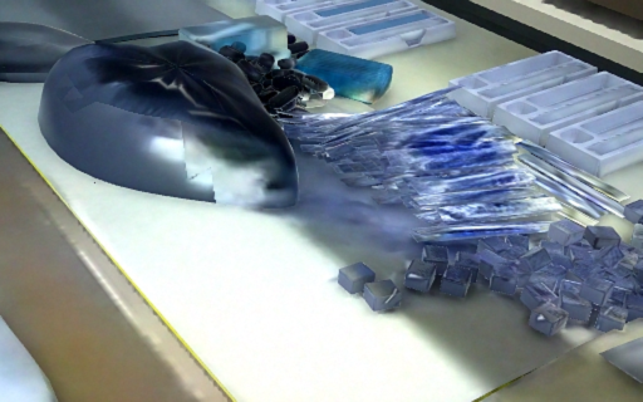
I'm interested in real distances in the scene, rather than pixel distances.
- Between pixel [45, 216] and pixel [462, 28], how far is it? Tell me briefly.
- Just about 90.7 cm.
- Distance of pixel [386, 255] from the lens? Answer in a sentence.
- The depth is 93.8 cm.
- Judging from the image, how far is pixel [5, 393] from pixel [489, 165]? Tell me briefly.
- Around 60.8 cm, point to point.
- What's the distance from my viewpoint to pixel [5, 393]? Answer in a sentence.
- I'd estimate 74.4 cm.
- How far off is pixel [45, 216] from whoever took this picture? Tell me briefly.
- Maybe 101.5 cm.
